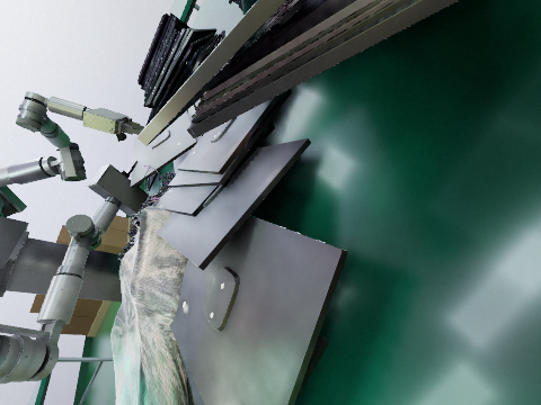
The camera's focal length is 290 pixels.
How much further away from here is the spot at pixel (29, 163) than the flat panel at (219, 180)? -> approximately 27.1 inches
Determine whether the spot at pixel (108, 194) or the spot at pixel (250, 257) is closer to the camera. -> the spot at pixel (250, 257)
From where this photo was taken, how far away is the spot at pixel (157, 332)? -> approximately 21.9 inches
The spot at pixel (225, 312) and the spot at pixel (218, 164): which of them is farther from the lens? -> the spot at pixel (218, 164)
